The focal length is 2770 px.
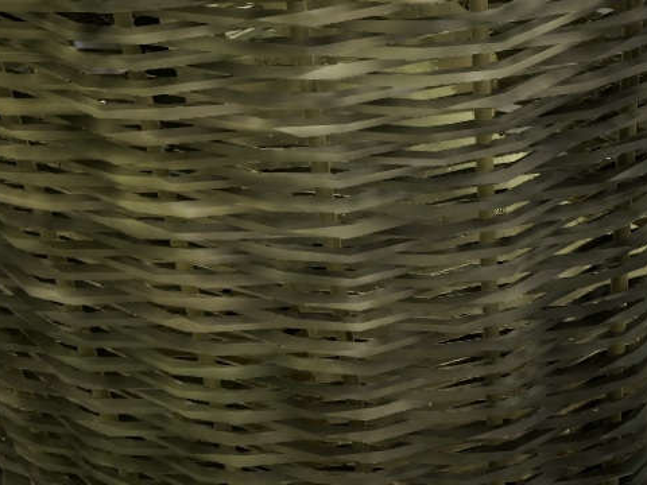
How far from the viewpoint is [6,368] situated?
560 millimetres

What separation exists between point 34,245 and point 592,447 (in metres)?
0.116

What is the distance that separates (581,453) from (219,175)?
0.319 ft

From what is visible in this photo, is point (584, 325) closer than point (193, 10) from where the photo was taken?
No

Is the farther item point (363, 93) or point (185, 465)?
point (185, 465)

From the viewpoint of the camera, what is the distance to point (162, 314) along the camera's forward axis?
51.4 cm

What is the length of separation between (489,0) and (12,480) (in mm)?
188

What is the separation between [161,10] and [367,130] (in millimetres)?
42

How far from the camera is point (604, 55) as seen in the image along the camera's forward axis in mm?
477

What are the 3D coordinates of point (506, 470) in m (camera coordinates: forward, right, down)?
(0.529, 0.035, 0.044)

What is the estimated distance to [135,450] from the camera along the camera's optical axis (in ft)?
1.787

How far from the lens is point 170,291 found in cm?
50.9

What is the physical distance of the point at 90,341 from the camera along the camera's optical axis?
52.8 cm

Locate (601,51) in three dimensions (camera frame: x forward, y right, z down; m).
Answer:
(0.477, 0.048, -0.033)

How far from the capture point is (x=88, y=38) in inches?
18.57

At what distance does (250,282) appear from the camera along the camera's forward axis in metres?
0.504

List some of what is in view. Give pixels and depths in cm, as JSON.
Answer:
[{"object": "wicker basket", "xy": [14, 341], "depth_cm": 54.8}]

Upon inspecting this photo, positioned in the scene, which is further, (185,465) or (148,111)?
(185,465)
